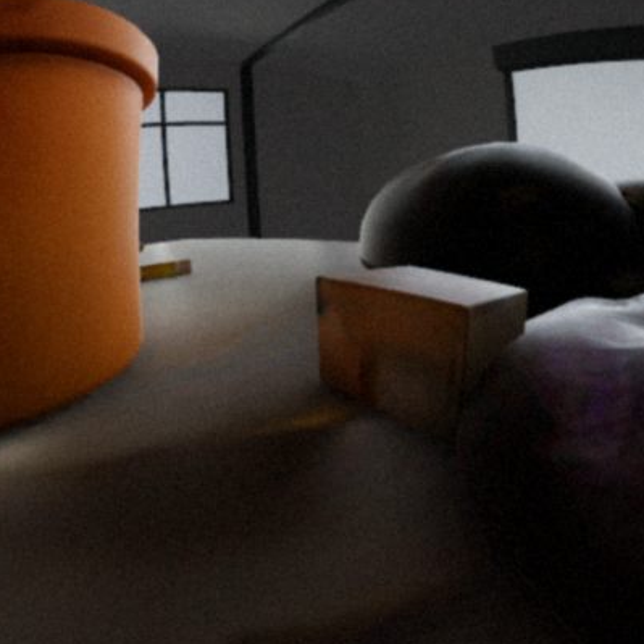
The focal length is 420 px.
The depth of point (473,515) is 5.1 cm.
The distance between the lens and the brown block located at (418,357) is 7.0 cm.
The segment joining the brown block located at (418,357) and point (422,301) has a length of 1.0 cm.
